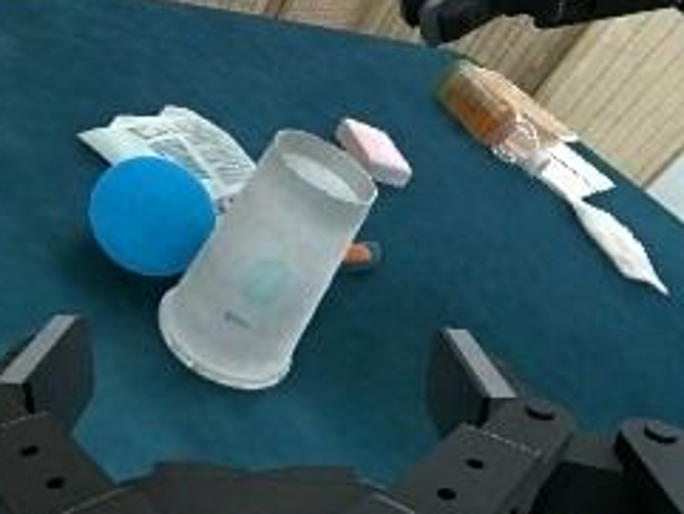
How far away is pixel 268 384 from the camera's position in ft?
0.963

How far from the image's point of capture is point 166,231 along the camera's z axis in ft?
0.904

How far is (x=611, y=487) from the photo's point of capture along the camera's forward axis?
10.1 cm

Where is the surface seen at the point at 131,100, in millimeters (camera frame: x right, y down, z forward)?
(-161, -112, 455)

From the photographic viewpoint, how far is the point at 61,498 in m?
0.065

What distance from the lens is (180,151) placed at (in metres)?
0.383

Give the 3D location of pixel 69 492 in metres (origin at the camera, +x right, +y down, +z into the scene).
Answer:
(-0.034, 0.029, 0.066)

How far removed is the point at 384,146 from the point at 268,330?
37.9cm

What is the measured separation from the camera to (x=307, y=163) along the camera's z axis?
281 millimetres

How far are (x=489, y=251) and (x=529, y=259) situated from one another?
0.066 meters

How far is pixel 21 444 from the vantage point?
0.075 metres

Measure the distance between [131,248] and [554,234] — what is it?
1.993 ft

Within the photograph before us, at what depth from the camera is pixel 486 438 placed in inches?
3.47
